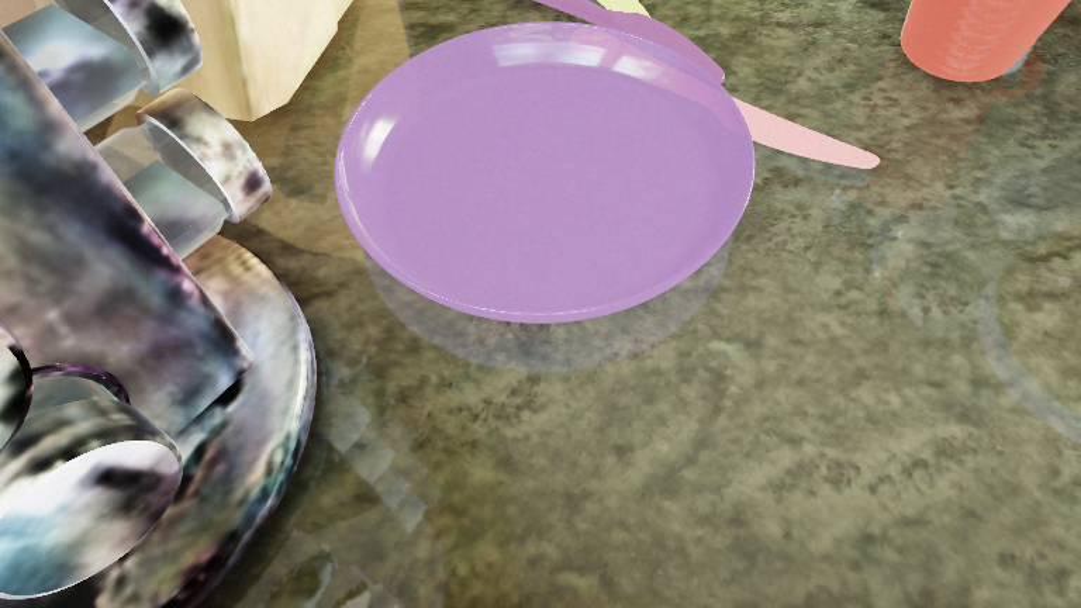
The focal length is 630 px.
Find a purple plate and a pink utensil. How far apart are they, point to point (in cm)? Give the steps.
Purple plate: at (539, 131), depth ≈ 31.6 cm
Pink utensil: at (784, 140), depth ≈ 30.1 cm
Difference in the image plane ≈ 11.8 cm
Depth difference = 31.6 − 30.1 = 1.5 cm
Distance = √(difference in the image plane² + depth difference²) = √(11.8² + 1.5²) = 11.9 cm
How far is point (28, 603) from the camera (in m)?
0.184
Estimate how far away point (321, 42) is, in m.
0.352
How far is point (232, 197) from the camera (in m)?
0.211
